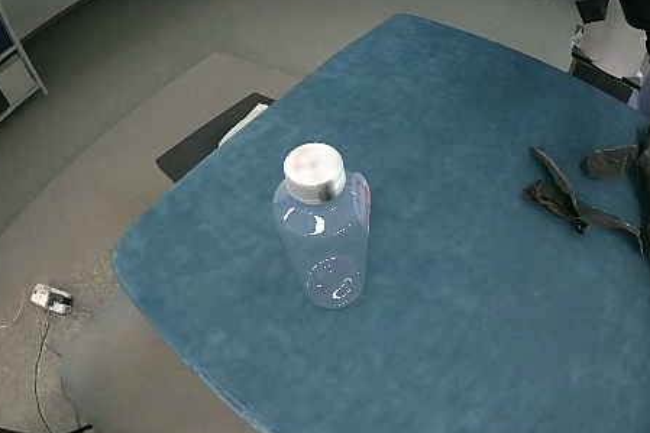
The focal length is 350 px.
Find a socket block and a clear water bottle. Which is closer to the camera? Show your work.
Socket block: at (45, 300), depth ≈ 108.5 cm
Clear water bottle: at (316, 245), depth ≈ 19.2 cm
Comparison: 19.2 < 108.5
Answer: clear water bottle
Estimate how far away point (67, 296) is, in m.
1.100
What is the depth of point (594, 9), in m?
0.238
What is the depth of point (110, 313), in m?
1.090
